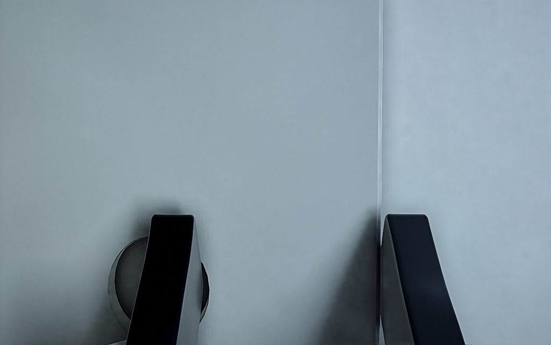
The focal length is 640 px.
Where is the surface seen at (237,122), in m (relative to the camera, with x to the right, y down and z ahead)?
(-0.007, -0.009, 0.115)

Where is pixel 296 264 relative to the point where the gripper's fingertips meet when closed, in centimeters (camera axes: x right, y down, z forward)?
(0.1, 0.4, -0.1)

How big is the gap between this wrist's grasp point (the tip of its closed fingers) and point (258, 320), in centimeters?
1.5

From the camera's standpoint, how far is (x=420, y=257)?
10.1 centimetres

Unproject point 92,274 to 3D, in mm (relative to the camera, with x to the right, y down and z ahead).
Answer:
(-35, 19, 121)

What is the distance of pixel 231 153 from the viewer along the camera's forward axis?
11.6 centimetres

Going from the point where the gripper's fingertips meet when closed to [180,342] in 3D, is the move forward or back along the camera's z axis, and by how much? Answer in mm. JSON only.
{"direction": "back", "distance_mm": 24}

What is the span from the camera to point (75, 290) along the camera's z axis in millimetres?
122

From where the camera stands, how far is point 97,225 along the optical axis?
120 millimetres

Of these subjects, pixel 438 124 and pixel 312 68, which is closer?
pixel 312 68

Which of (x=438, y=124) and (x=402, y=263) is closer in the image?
(x=402, y=263)

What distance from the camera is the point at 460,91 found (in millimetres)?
136

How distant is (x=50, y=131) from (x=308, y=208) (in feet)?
0.16

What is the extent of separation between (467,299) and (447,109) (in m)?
0.04

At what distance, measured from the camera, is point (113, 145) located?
118mm

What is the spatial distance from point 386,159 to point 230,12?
49 millimetres

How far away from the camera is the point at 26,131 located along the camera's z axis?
0.12 meters

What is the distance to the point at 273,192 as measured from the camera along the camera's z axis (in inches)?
4.55

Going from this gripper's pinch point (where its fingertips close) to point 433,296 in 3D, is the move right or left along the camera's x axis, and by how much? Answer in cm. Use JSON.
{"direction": "right", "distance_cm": 2.1}

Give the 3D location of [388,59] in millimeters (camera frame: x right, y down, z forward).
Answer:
(24, -24, 137)

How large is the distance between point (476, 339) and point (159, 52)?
91 millimetres

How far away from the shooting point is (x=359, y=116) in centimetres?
11.3
